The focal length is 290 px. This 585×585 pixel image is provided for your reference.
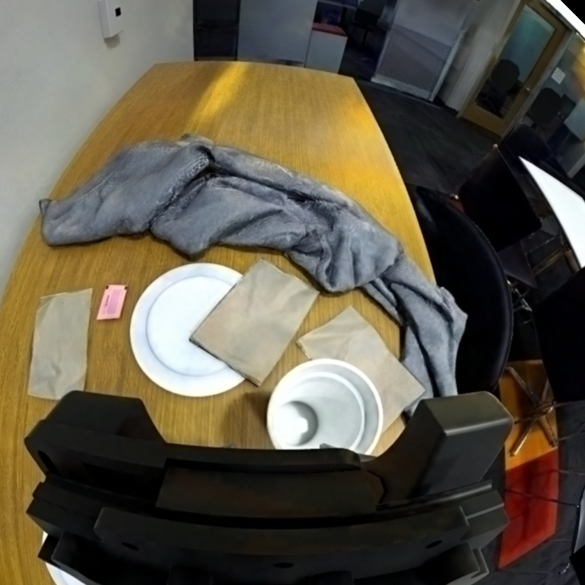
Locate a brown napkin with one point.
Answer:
[275, 317]

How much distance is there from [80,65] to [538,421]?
251.7 centimetres

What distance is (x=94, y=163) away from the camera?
0.481 metres

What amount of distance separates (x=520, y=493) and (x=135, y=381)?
1712mm

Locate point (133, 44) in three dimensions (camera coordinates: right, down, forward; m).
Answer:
(-0.501, -0.842, 0.618)

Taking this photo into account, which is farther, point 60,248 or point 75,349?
point 60,248

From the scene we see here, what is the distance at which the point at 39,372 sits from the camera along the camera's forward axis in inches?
11.19

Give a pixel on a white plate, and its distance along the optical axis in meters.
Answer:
(206,283), 0.382 meters

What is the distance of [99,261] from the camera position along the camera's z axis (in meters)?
0.381

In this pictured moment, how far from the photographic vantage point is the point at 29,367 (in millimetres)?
281

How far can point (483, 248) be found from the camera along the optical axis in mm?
528

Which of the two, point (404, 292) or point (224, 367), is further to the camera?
point (404, 292)

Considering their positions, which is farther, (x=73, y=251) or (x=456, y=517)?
(x=73, y=251)

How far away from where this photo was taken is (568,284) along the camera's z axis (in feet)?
2.464

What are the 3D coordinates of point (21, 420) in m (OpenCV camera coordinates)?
(-0.372, 0.169, 0.247)

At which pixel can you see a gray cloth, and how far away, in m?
(249,217), 0.401 m

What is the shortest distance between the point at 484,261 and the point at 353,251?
13.36 inches

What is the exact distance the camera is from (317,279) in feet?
1.337

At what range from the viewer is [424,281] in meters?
0.397

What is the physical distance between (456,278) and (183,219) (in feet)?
1.868
